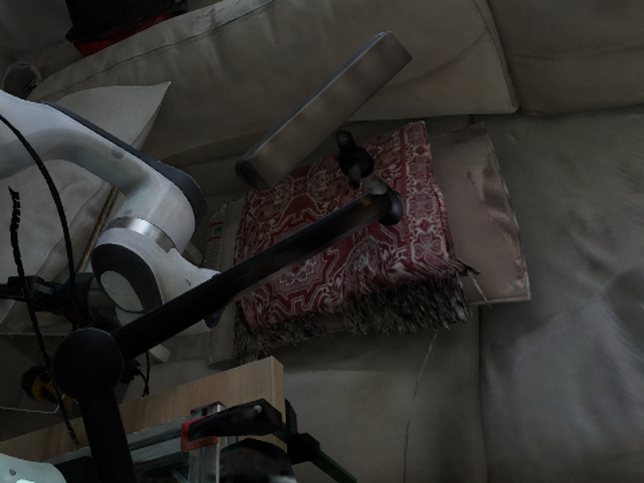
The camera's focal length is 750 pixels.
- The surface at [171, 370] to the surface at [546, 250], how far (m)?
- Around 0.69 metres
- How far does the camera sit from the surface at [171, 370] (m)?
- Around 1.39 metres
- Determine the additional camera distance of the surface at [337, 349] over the surface at [188, 440]. (in m)
- Around 0.51 metres
- What is the depth value of the surface at [430, 332] (m)?
- Around 1.24 metres
- So how far away from us is the surface at [546, 250] in this picture (m)?
- Around 1.24 metres
- When you look at this photo, can you tell me which of the two, the surface at [293, 413] or the surface at [483, 50], is positioned farther away from the camera that took it?
- The surface at [483, 50]
